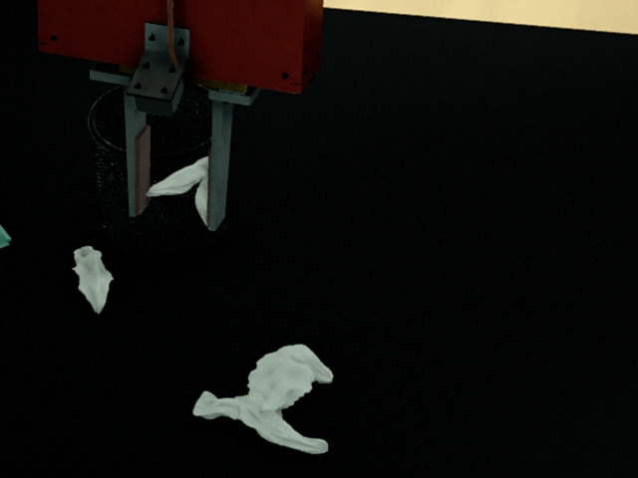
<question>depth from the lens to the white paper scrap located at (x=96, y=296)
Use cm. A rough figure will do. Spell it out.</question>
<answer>one hundred forty-nine centimetres</answer>
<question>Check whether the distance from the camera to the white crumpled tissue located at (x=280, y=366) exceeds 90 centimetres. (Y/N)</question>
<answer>Y</answer>
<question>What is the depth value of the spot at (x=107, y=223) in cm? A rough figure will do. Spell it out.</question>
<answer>one hundred fifty-three centimetres</answer>
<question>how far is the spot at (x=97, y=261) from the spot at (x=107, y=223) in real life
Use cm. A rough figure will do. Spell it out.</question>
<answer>three centimetres</answer>
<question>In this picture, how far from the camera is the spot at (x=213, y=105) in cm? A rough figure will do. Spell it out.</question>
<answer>one hundred thirty-seven centimetres</answer>
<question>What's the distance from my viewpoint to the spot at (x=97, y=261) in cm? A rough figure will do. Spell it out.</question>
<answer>one hundred fifty-one centimetres</answer>
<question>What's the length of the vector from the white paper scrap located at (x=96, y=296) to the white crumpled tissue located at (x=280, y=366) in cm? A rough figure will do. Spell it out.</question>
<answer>fourteen centimetres</answer>
